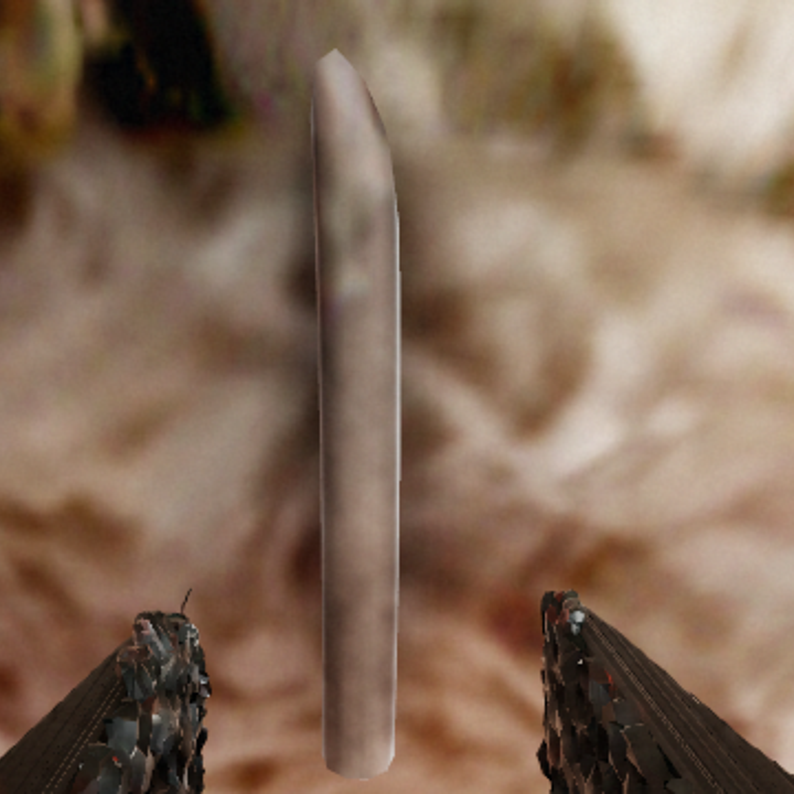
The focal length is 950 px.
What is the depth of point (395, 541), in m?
0.108
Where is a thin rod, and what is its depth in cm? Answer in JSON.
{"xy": [358, 713], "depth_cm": 11.1}
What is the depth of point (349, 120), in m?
0.091
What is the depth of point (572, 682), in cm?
8.7
